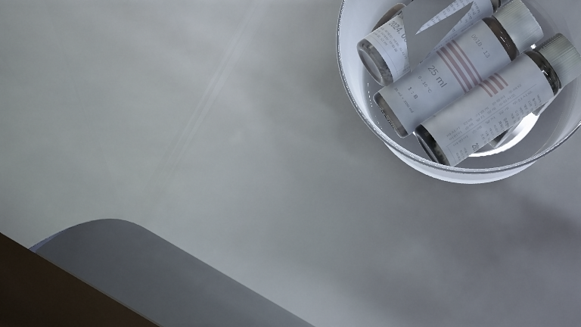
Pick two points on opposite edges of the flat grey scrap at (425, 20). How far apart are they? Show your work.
Actual size ≈ 2.1 cm
Edges: (408, 4), (443, 37)
Apparent size = sqrt((443 - 408)^2 + (37 - 4)^2) = 48 px
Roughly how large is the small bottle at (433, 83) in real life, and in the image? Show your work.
Actual size ≈ 6.5 cm
Edges: (385, 118), (506, 32)
Apparent size = sqrt((506 - 385)^2 + (118 - 32)^2) = 148 px
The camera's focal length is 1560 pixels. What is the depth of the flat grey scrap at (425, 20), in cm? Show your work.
Distance = focal length * actual size / apparent size = 1560 * 2.1 / 48 = 68.2 cm
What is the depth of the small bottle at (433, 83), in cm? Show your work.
Distance = focal length * actual size / apparent size = 1560 * 6.5 / 148 = 68.5 cm
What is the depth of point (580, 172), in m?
0.71
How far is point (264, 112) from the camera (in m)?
0.73
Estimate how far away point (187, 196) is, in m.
0.72
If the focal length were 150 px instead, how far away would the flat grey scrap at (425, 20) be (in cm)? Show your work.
Distance = focal length * actual size / apparent size = 150 * 2.1 / 48 = 6.6 cm
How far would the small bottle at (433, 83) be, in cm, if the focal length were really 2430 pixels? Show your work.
Distance = focal length * actual size / apparent size = 2430 * 6.5 / 148 = 106.7 cm
